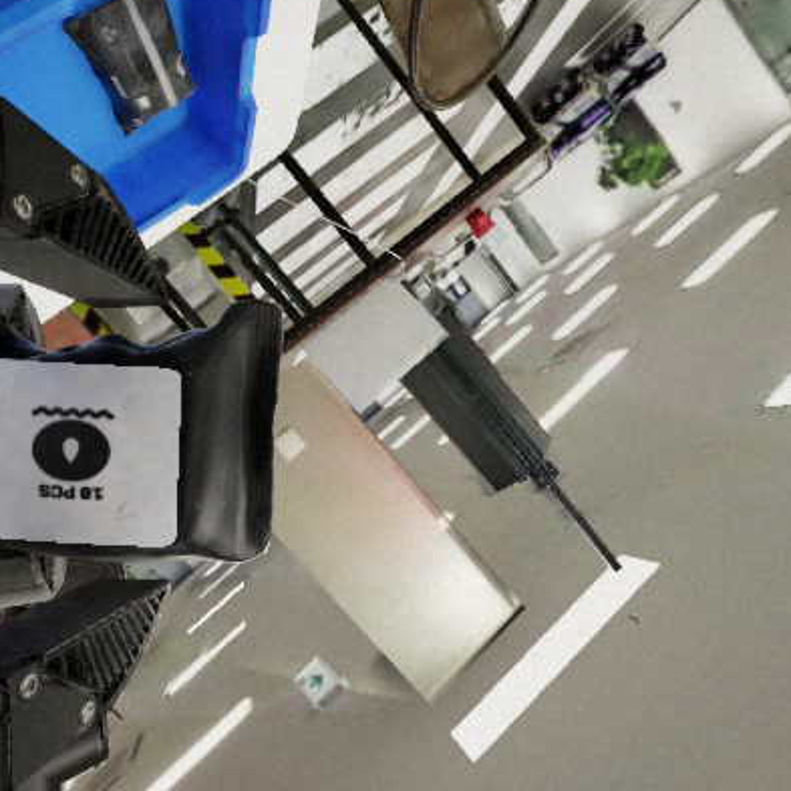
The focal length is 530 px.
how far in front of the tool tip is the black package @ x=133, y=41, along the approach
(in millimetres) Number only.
227
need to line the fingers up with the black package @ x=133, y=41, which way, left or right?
left
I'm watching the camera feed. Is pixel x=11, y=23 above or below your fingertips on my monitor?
above
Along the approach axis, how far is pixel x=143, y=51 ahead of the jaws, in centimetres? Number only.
23.6
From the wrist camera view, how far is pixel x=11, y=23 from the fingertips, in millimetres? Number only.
274
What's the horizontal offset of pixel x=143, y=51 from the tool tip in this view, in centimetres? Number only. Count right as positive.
-13.2
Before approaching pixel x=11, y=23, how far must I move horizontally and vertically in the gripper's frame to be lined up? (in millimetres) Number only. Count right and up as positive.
-127, 228
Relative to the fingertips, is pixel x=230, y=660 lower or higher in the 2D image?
lower
